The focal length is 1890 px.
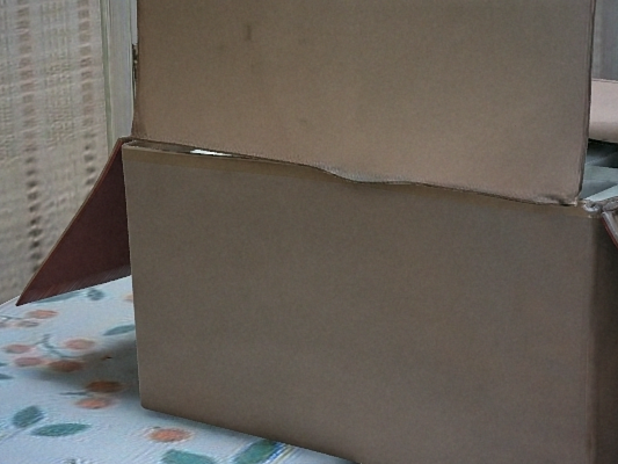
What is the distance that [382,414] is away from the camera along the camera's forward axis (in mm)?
1088

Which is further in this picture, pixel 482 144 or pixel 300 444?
pixel 300 444

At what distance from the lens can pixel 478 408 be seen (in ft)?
3.424

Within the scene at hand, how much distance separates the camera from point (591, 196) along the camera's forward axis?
1.052 metres

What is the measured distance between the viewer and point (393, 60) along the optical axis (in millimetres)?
1031

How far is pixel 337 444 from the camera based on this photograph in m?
1.114

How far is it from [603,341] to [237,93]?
0.858 feet

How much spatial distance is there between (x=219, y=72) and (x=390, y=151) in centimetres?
12.8

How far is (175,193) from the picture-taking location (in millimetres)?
1141

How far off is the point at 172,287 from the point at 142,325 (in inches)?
1.55

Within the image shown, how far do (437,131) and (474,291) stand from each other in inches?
3.52

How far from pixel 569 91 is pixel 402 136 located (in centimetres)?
10.6

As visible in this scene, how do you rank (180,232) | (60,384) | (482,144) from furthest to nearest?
(60,384)
(180,232)
(482,144)

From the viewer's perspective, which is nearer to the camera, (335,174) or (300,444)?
(335,174)

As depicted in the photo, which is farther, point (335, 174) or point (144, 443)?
point (144, 443)

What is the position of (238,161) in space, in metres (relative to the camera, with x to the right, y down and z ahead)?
(-0.041, -0.041, 1.107)

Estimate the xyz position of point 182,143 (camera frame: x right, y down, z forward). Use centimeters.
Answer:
(-7.5, -5.3, 112.9)

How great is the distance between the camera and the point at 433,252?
1038mm

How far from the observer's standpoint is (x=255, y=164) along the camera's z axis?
3.608 ft

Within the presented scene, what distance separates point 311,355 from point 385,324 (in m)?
0.061

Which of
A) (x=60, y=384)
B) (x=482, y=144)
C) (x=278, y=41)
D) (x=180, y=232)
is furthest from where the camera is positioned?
(x=60, y=384)

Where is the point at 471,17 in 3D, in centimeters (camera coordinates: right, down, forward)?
(8.6, -11.3, 99.7)

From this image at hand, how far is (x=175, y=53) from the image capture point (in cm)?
112.5
